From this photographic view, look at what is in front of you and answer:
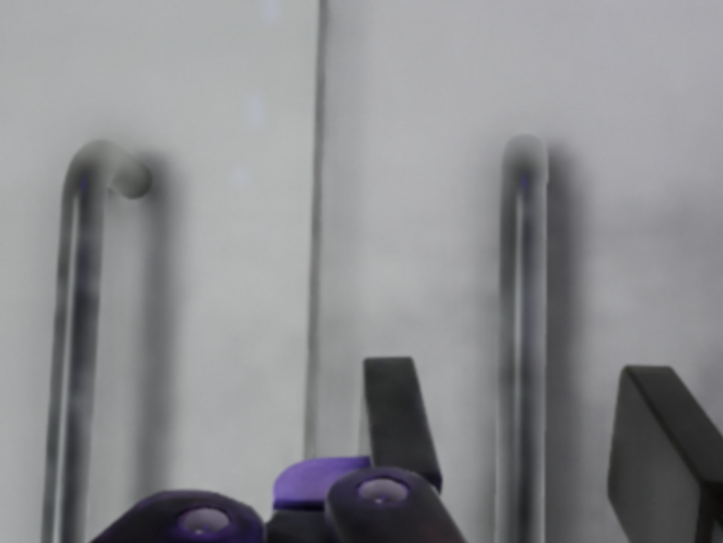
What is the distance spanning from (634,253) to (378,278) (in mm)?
49

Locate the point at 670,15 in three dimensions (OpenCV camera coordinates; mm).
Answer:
(60, -50, 235)

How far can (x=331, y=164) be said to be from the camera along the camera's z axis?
0.789ft

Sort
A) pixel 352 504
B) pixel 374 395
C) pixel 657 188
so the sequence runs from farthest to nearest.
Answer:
pixel 657 188, pixel 374 395, pixel 352 504

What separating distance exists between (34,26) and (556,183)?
4.51 inches

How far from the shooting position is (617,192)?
23.0 cm

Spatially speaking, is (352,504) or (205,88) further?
(205,88)

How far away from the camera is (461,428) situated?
22.7cm

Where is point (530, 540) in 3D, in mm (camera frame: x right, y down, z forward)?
(27, 44, 193)

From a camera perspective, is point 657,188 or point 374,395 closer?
point 374,395

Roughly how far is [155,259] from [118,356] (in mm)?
21

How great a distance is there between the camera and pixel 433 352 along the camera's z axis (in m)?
0.231

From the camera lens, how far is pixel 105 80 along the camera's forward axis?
251mm

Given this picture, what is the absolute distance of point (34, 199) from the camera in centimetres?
24.9

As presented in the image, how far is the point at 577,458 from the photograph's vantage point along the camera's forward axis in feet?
0.731

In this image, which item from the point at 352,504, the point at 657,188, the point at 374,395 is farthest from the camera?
the point at 657,188

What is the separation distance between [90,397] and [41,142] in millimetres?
65

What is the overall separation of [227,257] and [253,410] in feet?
0.102

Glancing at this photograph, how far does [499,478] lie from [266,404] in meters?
0.056

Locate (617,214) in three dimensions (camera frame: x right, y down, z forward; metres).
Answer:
(0.049, -0.011, 0.230)

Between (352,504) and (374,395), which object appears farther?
(374,395)

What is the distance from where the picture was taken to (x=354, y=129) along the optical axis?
241mm

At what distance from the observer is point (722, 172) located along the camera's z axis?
0.228 m
